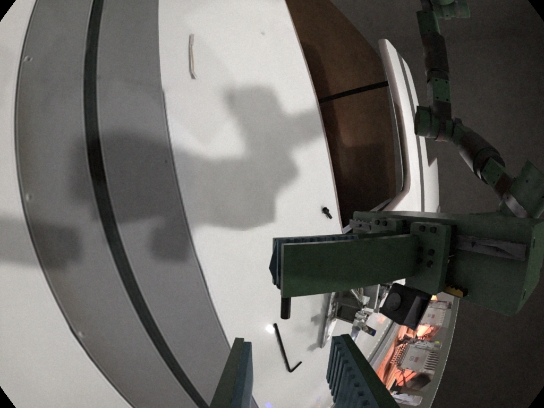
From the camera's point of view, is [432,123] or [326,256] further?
[432,123]

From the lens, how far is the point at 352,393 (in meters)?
0.048

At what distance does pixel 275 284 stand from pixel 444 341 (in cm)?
135.3

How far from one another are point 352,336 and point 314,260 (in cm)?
31.9

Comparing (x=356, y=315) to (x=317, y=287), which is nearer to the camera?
(x=317, y=287)

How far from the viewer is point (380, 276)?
10.2 cm

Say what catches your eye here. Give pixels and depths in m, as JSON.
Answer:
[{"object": "silver bracket", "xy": [350, 310], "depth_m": 0.344}]

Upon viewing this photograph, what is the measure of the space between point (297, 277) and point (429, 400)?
113.2 centimetres

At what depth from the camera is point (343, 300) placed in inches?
13.66

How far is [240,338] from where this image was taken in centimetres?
7.6

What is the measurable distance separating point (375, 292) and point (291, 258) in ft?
1.123

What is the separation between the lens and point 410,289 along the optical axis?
124 mm

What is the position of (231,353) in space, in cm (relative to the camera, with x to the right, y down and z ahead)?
(-1.4, 5.2, 6.6)

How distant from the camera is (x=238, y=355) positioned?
0.214ft

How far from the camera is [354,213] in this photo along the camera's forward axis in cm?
19.6

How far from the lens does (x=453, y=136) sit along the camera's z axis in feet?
1.220

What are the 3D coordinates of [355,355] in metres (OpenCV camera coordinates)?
(0.029, 0.052, 0.062)

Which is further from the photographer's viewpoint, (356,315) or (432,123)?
(432,123)
